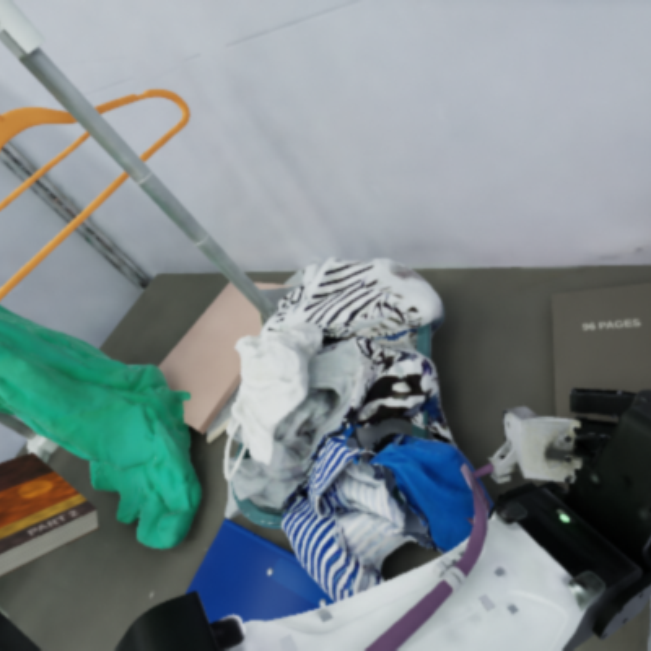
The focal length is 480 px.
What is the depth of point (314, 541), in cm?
48.5
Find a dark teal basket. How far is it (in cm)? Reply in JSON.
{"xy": [261, 513], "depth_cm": 53.6}
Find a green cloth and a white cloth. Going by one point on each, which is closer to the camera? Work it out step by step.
Green cloth: at (117, 407), depth ≈ 74.0 cm
White cloth: at (266, 386), depth ≈ 53.1 cm
Compare the depths: 53.1 < 74.0
Closer: white cloth
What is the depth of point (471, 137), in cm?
59.4
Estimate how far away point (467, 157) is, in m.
0.618
